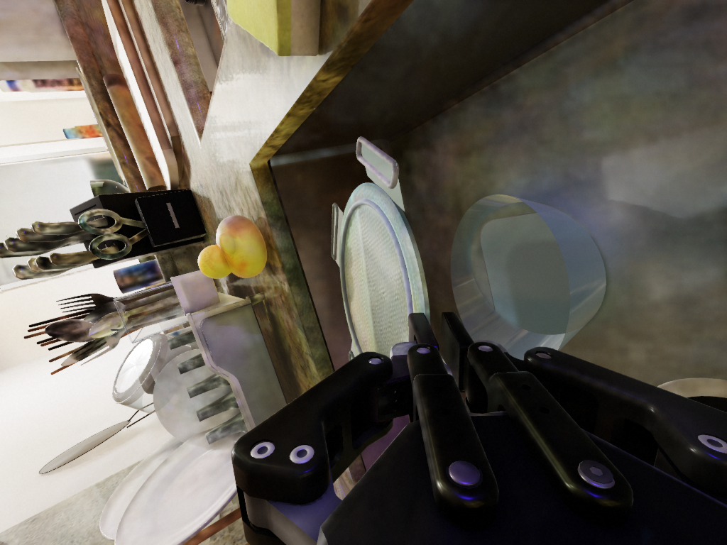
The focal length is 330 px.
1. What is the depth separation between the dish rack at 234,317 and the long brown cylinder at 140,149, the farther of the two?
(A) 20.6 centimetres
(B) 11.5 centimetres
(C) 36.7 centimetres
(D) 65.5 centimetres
C
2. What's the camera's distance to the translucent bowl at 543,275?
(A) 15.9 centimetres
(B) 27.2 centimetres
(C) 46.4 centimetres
B
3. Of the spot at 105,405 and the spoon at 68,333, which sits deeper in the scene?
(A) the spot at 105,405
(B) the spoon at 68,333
A
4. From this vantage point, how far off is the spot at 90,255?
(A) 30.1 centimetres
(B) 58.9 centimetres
B
